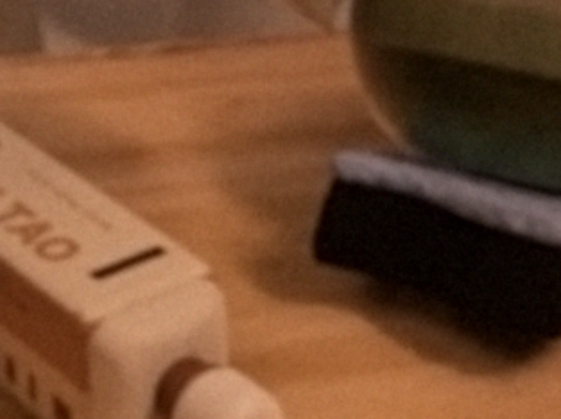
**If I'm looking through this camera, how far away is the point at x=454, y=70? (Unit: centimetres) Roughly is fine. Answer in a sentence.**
By my estimate, the point at x=454, y=70 is 69 centimeters from the camera.

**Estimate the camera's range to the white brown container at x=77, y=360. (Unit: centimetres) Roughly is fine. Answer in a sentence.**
Seen from the camera, the white brown container at x=77, y=360 lies at a depth of 62 centimeters.

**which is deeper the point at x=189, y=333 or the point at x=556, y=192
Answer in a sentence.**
Between the point at x=189, y=333 and the point at x=556, y=192, the object deeper in the scene is the point at x=556, y=192.

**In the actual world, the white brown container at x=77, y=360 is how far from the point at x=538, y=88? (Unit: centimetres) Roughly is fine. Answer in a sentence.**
The Euclidean distance from the white brown container at x=77, y=360 to the point at x=538, y=88 measures 20 centimeters.

